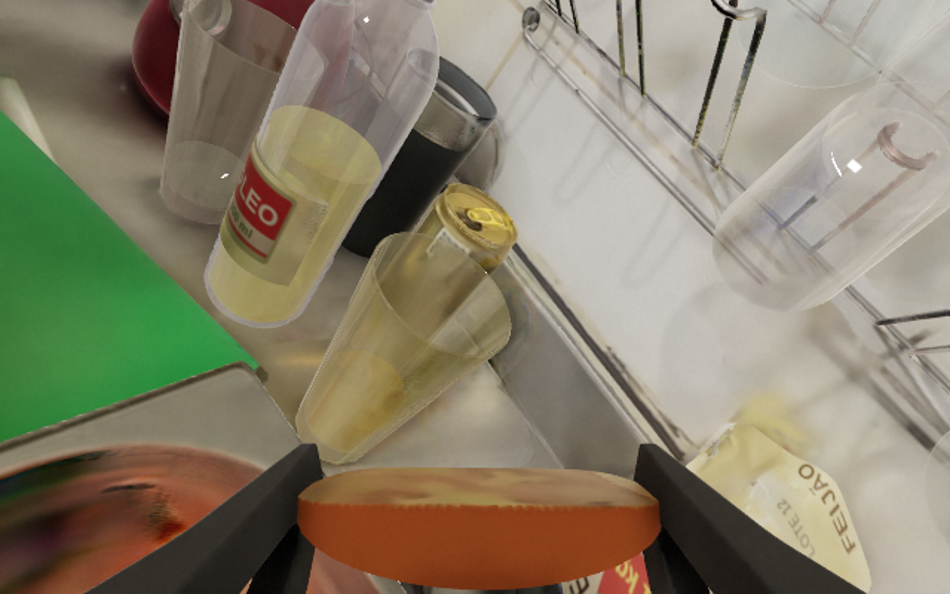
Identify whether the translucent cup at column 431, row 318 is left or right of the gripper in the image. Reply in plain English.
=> Compared with the jaws, the translucent cup at column 431, row 318 is off to the left.
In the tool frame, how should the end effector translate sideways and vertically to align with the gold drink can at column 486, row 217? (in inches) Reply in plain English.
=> The in-plane displacement from the gripper axis to the gold drink can at column 486, row 217 amounts to 0.1in to the right and 1.1in down.
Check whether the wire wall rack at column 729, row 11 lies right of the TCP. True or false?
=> True
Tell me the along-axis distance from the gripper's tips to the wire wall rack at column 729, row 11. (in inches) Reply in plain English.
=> Ignoring sideways offset, the wire wall rack at column 729, row 11 is ahead of the fingertips along the gripper's pointing direction by 5.7in.
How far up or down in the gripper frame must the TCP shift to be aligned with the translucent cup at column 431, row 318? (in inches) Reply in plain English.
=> In gripper coordinates, the vertical correction needed to align with the translucent cup at column 431, row 318 is 3.3in down.
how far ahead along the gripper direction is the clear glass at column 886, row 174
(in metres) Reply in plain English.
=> Along where the gripper points, the separation between its tips and the clear glass at column 886, row 174 is 0.089m.
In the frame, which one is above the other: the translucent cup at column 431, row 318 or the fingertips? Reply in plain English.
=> The translucent cup at column 431, row 318 appears above the fingertips in the frame.
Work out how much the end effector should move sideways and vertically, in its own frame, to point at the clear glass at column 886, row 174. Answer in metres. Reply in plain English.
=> The in-plane displacement from the gripper axis to the clear glass at column 886, row 174 amounts to 0.130m to the right and 0.037m up.
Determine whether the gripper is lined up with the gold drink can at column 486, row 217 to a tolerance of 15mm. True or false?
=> False
